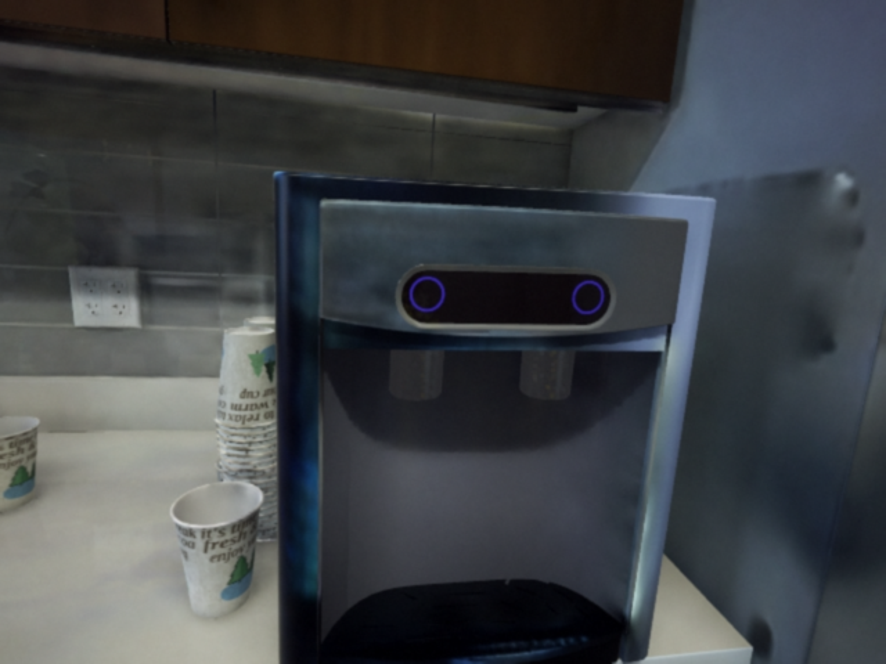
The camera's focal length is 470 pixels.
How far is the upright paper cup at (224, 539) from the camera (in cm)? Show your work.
Actual span ≈ 13.5 cm
Opposite edges: (211, 482), (240, 607)
Span in pixels = sqrt((240 - 211)^2 + (607 - 482)^2) = 128 px
Depth = focal length * actual span / span in pixels = 470 * 13.5 / 128 = 49.6 cm
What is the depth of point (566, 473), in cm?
49.3
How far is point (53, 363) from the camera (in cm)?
89.4
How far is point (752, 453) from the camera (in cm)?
50.9
